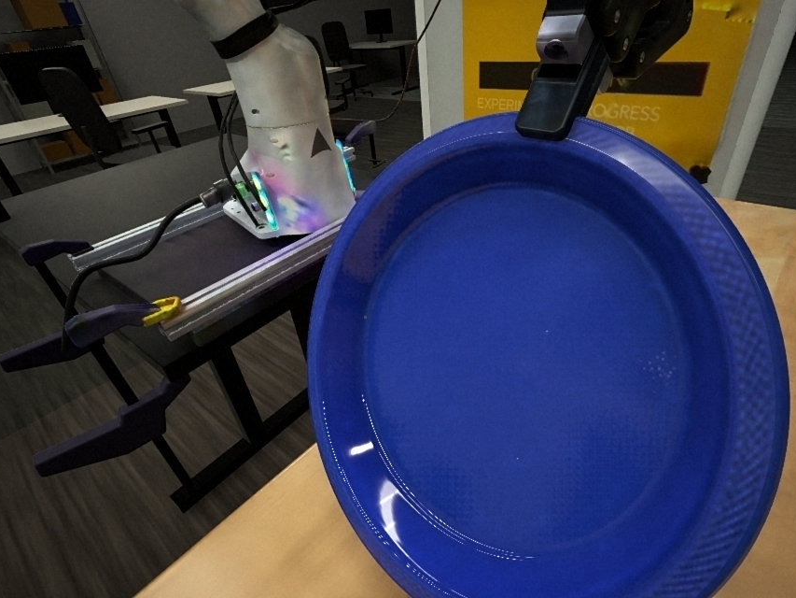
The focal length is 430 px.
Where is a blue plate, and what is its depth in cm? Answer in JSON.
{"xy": [636, 340], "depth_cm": 16.6}
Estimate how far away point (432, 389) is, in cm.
22.7
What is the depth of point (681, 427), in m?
0.15
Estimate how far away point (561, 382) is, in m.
0.18
